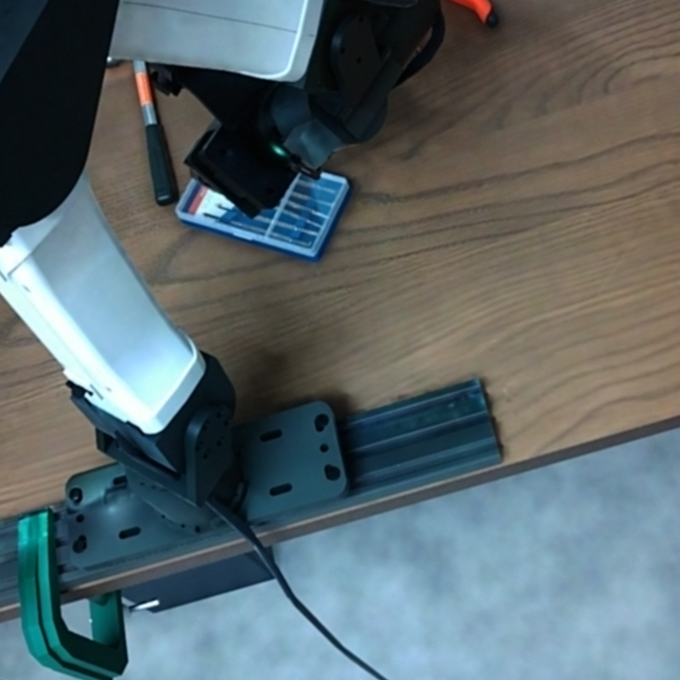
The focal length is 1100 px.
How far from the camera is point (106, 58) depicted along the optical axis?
1.457 feet

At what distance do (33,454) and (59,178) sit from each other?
0.45 metres

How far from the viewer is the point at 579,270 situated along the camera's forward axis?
0.81 m

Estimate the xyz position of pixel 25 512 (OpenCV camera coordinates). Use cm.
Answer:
(-23.8, 13.1, 83.2)

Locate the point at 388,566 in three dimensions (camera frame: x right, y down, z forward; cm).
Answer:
(6.7, 31.1, 150.9)

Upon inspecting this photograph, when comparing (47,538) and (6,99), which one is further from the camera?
(47,538)

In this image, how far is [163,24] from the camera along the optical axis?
498 millimetres

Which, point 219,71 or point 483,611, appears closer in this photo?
point 219,71

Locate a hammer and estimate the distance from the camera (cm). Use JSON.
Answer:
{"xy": [164, 180], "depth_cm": 91.9}

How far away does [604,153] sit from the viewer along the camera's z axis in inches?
33.41

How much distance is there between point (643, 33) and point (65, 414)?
1.814ft

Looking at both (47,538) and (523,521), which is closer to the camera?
(47,538)

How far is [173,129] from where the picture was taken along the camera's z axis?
0.96 metres

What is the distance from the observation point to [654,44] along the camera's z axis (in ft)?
2.89

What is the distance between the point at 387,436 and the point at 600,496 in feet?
2.60

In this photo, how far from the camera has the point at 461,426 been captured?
2.526 ft

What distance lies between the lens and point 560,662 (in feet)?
4.61

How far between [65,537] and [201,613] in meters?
0.78
